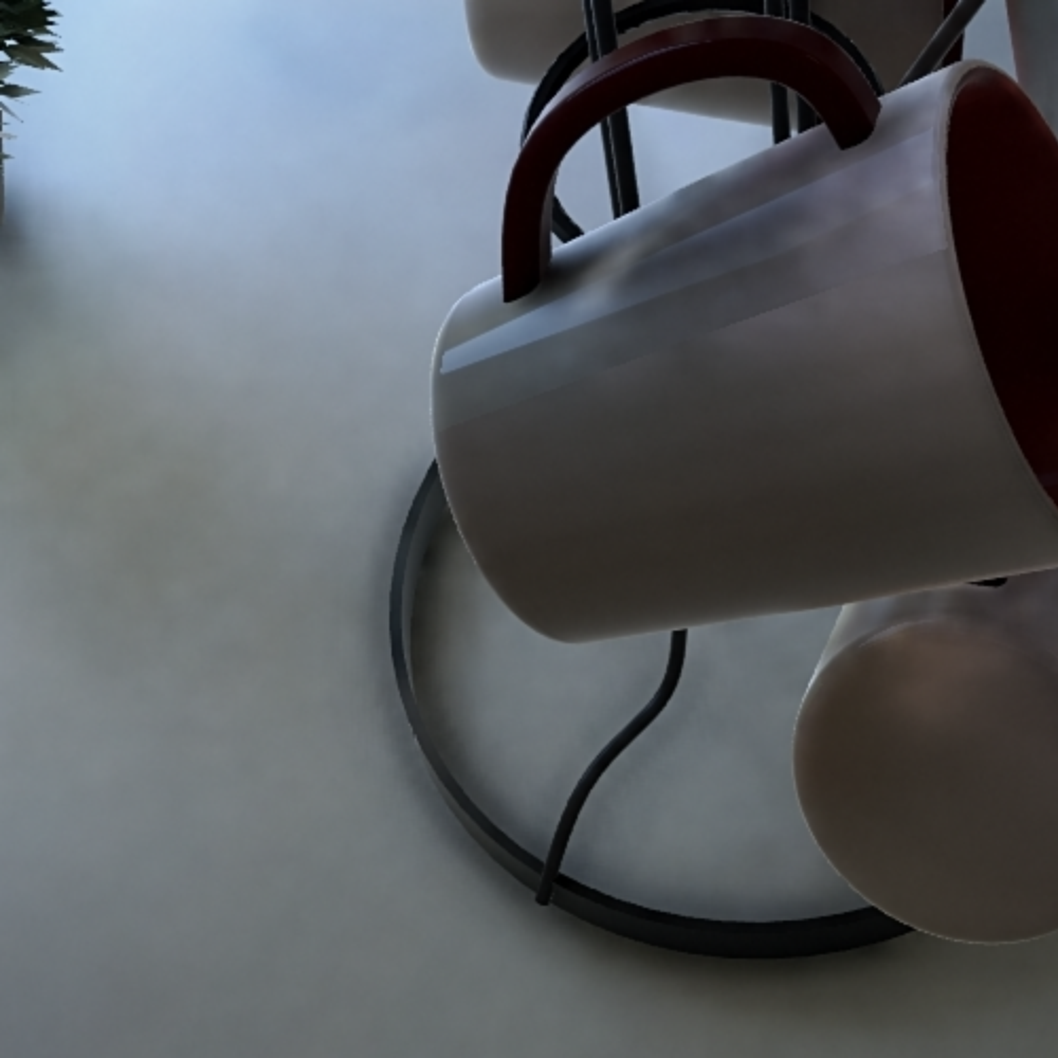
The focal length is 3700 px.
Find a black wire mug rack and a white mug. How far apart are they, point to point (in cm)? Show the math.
Black wire mug rack: at (614, 915), depth ≈ 87.3 cm
White mug: at (978, 415), depth ≈ 60.2 cm
Difference across the image ≈ 12.7 cm
Depth difference = 87.3 − 60.2 = 27.1 cm
Straight-line distance = √(difference across the image² + depth difference²) = √(12.7² + 27.1²) = 29.9 cm
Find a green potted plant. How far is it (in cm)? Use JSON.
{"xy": [15, 30], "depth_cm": 94.7}
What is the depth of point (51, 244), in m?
1.000
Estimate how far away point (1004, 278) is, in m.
0.684
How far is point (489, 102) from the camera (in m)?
1.015
